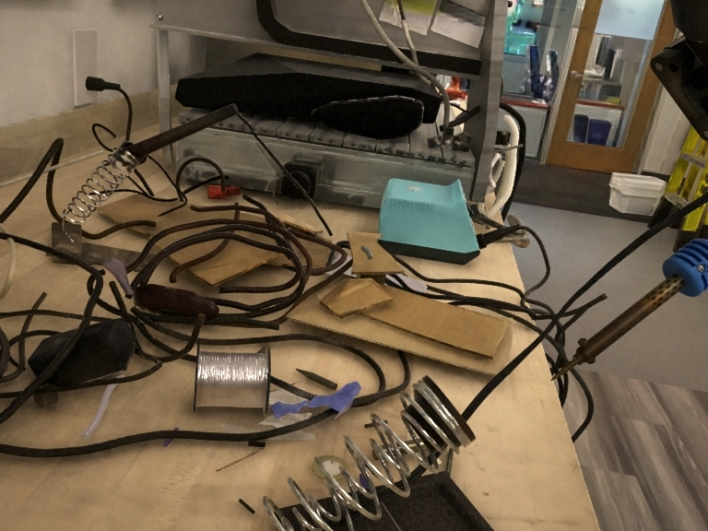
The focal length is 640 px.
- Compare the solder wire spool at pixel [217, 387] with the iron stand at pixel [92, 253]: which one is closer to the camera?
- the solder wire spool
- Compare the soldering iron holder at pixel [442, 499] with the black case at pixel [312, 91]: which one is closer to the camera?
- the soldering iron holder
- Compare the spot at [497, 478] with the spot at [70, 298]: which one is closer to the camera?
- the spot at [497, 478]
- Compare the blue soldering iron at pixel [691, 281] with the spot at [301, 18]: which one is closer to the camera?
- the blue soldering iron at pixel [691, 281]
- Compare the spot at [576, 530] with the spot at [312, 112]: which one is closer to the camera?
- the spot at [576, 530]
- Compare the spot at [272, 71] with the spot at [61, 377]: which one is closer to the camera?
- the spot at [61, 377]
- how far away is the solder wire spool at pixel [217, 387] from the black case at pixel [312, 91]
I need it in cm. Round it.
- 67 cm
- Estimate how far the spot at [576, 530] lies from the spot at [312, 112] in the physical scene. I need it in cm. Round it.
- 76 cm
